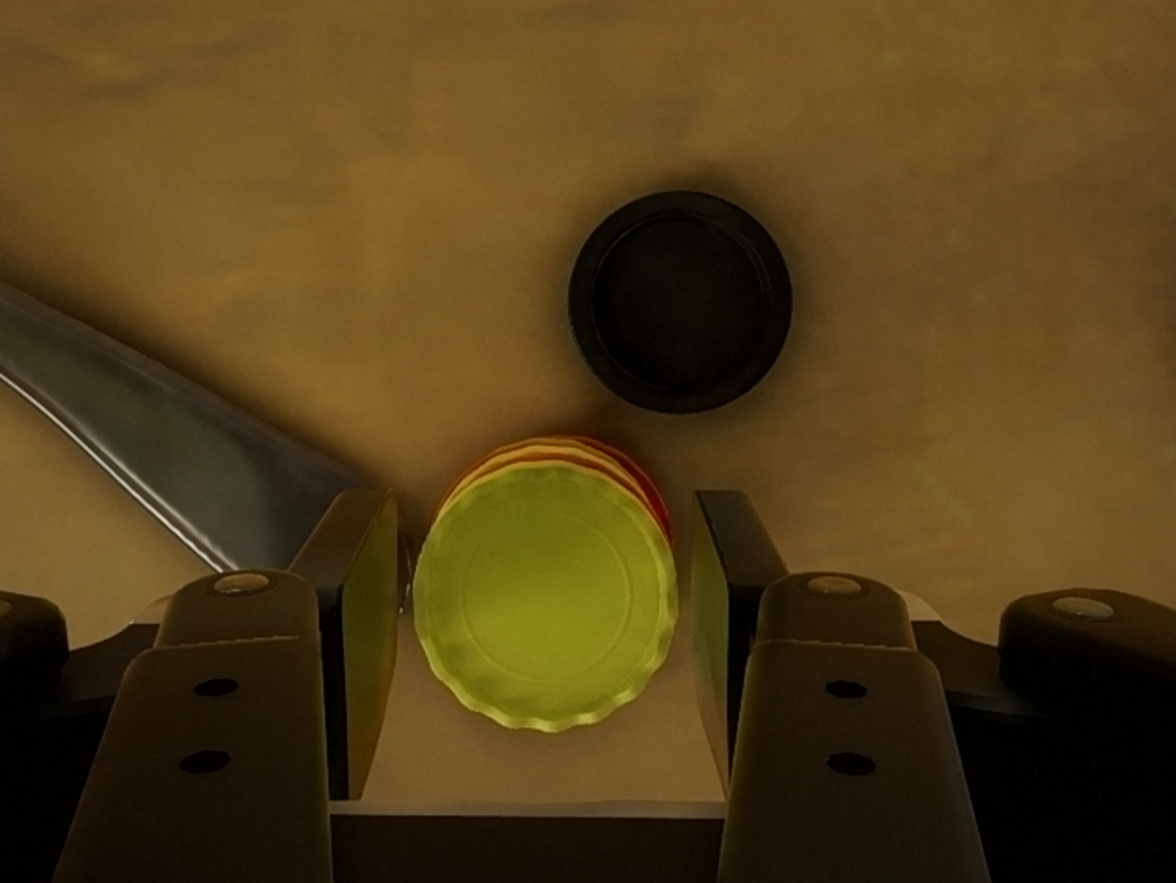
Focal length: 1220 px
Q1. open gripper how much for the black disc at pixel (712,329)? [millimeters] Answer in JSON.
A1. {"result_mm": 32}

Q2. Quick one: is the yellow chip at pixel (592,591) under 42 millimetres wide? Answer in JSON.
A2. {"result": true}

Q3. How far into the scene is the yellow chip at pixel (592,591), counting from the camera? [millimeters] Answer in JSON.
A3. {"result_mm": 148}

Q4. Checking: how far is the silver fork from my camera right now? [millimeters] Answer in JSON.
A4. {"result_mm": 178}

